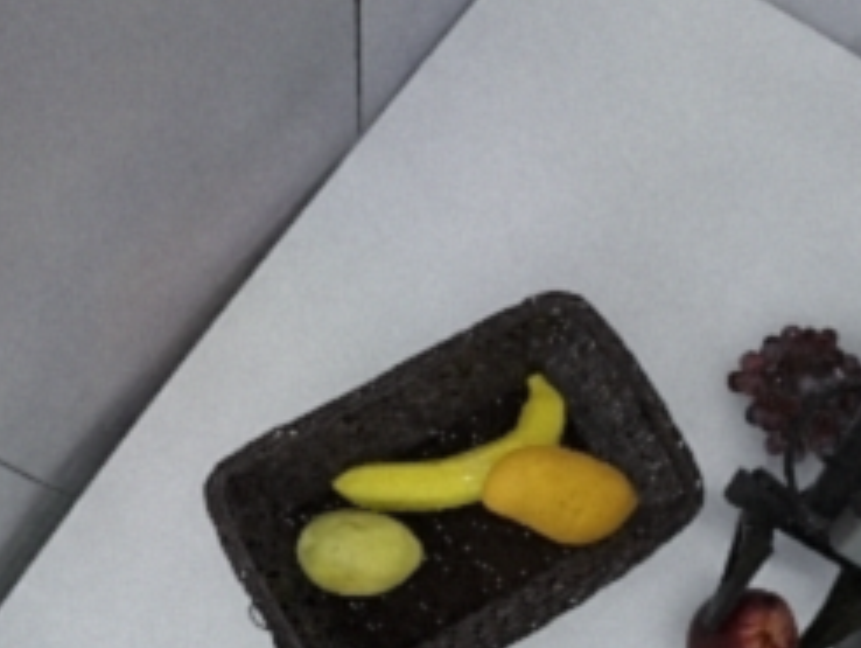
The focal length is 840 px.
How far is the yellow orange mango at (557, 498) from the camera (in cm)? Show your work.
Real span ~ 6.0 cm
Opposite edges: (542, 531), (579, 452)
Span in pixels = sqrt((579 - 542)**2 + (531 - 452)**2) = 87 px
Depth = focal length * real span / span in pixels = 840 * 6.0 / 87 = 57.9 cm
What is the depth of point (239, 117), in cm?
53.5
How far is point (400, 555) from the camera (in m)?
0.521
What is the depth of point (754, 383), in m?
0.607
